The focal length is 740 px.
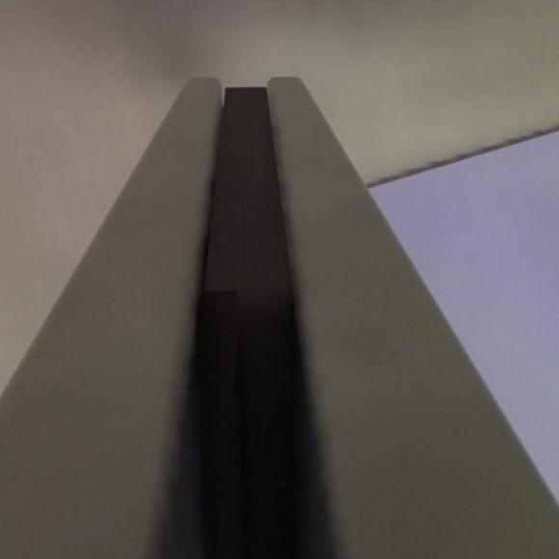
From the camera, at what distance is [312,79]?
0.153 metres

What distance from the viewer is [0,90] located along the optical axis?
151 millimetres

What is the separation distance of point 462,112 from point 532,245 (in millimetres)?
36

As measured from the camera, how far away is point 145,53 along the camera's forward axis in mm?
149

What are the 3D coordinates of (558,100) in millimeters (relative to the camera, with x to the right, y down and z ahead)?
(59, -38, 157)

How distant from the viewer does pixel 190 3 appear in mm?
145

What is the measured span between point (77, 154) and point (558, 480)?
151 mm

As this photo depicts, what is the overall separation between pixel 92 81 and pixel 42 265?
4.4 centimetres

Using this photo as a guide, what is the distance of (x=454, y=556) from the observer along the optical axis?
21 mm

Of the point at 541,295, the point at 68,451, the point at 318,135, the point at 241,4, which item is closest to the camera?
the point at 68,451

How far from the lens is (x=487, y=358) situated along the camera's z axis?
0.182 meters

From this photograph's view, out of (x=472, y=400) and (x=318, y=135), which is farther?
(x=318, y=135)

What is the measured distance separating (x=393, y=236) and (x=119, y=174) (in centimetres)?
12.5

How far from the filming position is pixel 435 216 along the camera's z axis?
0.165 meters

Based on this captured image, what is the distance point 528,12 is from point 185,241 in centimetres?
13.1

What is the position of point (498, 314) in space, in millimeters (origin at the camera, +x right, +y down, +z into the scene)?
(53, 8, 177)

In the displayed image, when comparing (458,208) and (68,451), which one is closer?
(68,451)

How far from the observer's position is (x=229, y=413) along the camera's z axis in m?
0.040

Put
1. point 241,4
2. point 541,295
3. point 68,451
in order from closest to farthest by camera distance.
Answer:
point 68,451, point 241,4, point 541,295

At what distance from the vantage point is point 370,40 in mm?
150

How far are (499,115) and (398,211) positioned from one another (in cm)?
2.9

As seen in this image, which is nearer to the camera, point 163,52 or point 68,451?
point 68,451

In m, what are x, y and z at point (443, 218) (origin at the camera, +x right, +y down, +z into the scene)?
(0.037, -0.014, 0.165)
